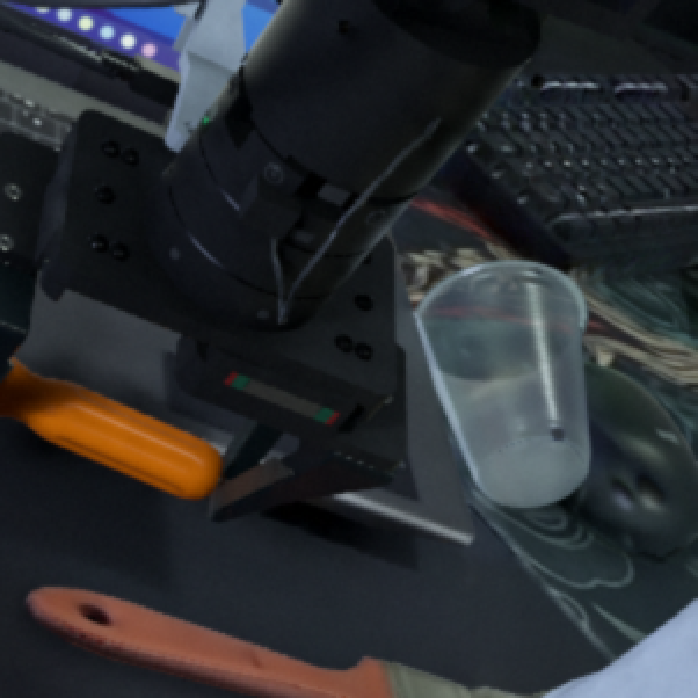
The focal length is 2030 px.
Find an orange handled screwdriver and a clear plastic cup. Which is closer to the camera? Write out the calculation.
Orange handled screwdriver: at (93, 439), depth: about 62.2 cm
Clear plastic cup: at (492, 316), depth: about 80.6 cm
Comparison: 62.2 < 80.6
Answer: orange handled screwdriver
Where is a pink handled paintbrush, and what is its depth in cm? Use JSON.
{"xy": [198, 652], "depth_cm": 62.2}
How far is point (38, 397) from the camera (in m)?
0.619
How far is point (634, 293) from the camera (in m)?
1.034
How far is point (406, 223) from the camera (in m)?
0.970
